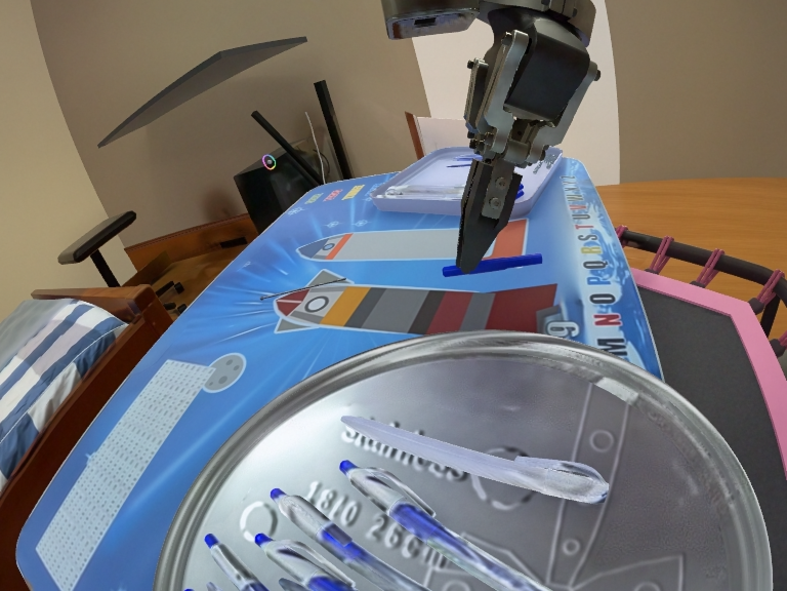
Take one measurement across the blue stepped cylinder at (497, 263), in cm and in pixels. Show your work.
Physical size ≈ 5.6 cm
Edge pixels: (442, 272), (542, 257)
Size in the image = sqrt((542 - 442)^2 + (272 - 257)^2) = 101 px
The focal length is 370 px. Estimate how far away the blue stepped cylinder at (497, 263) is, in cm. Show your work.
Depth = focal length * physical size / size in the image = 370 * 5.6 / 101 = 20.5 cm
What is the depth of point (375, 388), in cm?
19.7
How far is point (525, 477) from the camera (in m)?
0.126
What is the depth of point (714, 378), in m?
0.324
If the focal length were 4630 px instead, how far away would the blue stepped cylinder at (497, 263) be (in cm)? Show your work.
Depth = focal length * physical size / size in the image = 4630 * 5.6 / 101 = 256.7 cm
